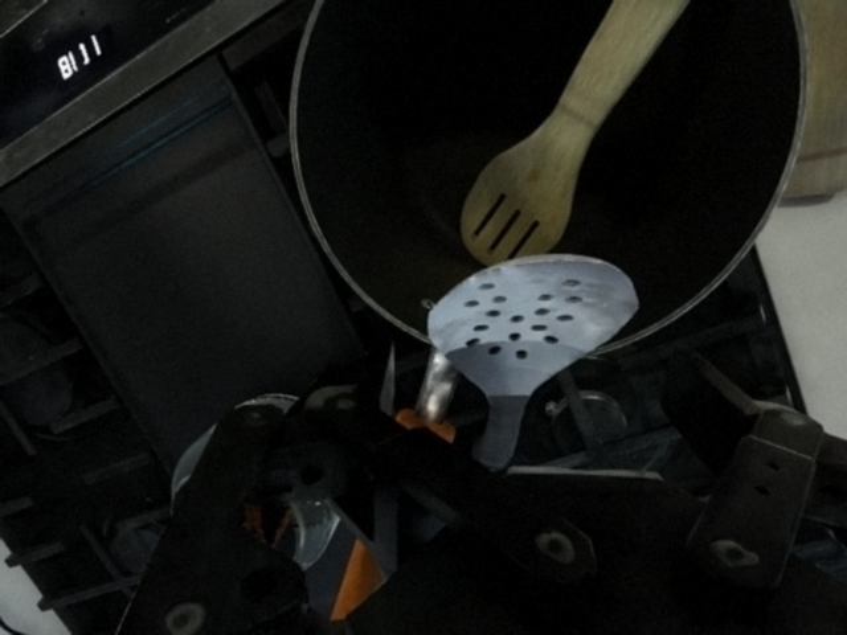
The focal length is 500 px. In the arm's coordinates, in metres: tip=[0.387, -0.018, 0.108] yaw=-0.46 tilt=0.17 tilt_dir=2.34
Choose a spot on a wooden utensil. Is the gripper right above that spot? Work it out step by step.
Wooden utensil: at (555, 166)
Where the gripper would land: (521, 330)
Offset right in the picture ~ 0.013 m
Offset up in the picture ~ 0.060 m
Picture right, in the arm's axes = (cos(yaw), sin(yaw)) = (cos(-0.46), sin(-0.46)) = (0.896, -0.444)
Picture up, in the arm's axes = (-sin(yaw), cos(yaw)) = (0.444, 0.896)
Move = offset right * picture right + offset up * picture up = 0.013 * (0.896, -0.444) + 0.060 * (0.444, 0.896) = (0.038, 0.048) m
Target = tip + move = (0.387, -0.018) + (0.038, 0.048) = (0.425, 0.030) m
Length of the move = sqrt(0.038**2 + 0.048**2) = 0.061 m
Lined up (within 0.02 m)? 0.061 >= 0.02, so no
